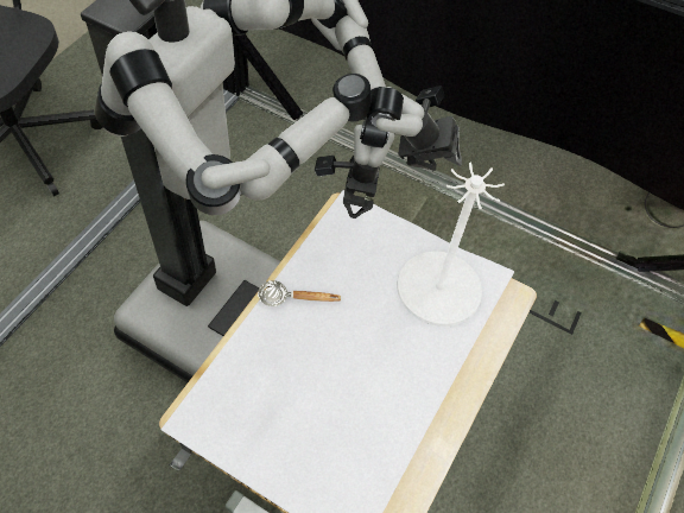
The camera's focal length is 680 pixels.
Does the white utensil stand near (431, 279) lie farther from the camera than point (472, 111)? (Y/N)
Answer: N
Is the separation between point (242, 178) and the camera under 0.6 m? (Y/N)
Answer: N
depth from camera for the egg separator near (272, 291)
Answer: around 1.7 m
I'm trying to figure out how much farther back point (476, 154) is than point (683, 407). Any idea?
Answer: around 0.6 m
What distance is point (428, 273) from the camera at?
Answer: around 1.7 m
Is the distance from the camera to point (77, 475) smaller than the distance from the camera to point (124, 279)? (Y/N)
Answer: Y
